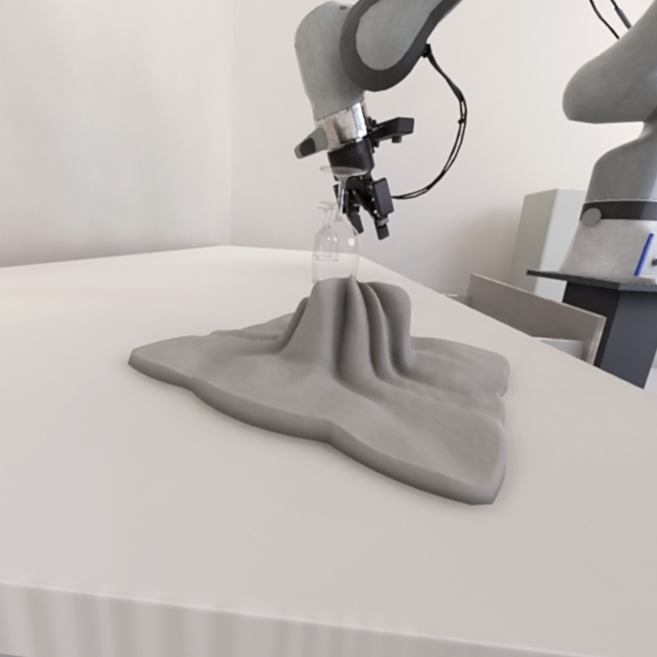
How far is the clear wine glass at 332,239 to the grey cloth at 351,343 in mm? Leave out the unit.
257
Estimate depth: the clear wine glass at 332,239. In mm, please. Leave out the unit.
368
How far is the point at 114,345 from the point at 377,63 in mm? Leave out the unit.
439
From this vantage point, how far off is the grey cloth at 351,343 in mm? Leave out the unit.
134
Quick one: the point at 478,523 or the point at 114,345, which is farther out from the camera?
point at 114,345
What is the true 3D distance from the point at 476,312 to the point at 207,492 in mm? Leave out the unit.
279
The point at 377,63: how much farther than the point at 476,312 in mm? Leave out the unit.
94
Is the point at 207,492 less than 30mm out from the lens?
no
